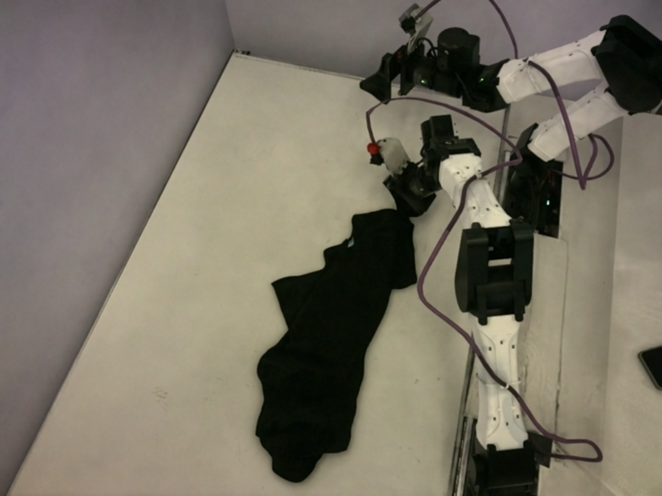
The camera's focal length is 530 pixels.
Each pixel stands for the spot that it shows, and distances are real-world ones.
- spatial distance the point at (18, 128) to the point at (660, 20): 118.5 cm
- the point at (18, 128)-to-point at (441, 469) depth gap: 15.5 cm
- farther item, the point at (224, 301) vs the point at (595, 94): the point at (224, 301)
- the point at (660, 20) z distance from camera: 107.0 cm
